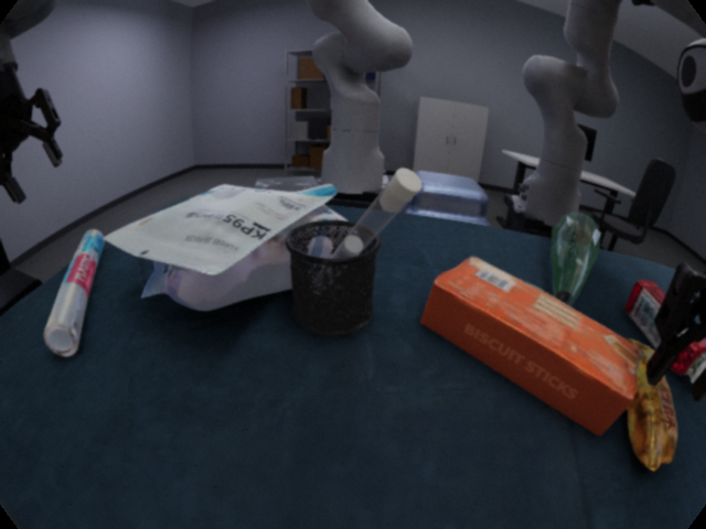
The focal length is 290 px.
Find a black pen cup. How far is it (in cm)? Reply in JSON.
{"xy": [349, 312], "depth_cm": 27.3}
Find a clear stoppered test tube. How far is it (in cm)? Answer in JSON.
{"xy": [360, 233], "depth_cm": 21.7}
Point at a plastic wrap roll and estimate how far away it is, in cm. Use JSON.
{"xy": [59, 338], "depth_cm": 20.3}
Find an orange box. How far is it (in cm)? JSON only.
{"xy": [488, 326], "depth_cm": 23.9}
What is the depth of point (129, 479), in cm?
12.5
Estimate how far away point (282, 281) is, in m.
0.317
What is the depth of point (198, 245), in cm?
23.2
